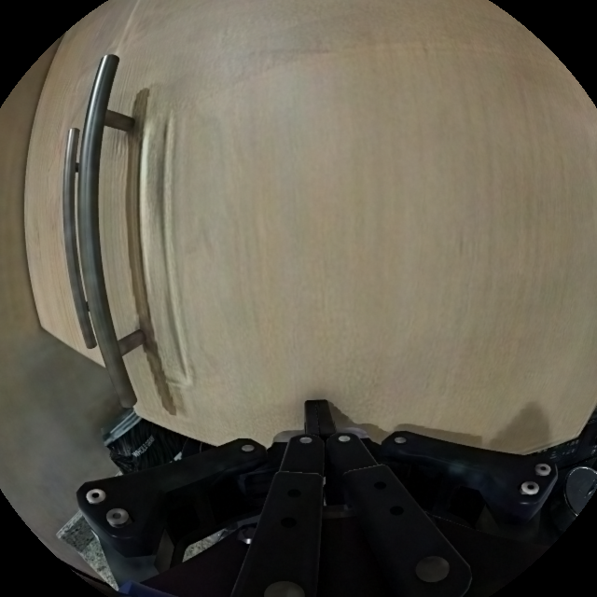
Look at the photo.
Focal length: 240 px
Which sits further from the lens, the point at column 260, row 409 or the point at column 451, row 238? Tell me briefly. Farther: the point at column 260, row 409
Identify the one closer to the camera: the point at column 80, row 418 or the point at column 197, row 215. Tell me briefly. The closer one is the point at column 197, row 215.
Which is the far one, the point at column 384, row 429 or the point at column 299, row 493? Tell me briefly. That would be the point at column 384, row 429.
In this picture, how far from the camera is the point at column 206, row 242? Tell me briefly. I'd estimate 10.4 centimetres.
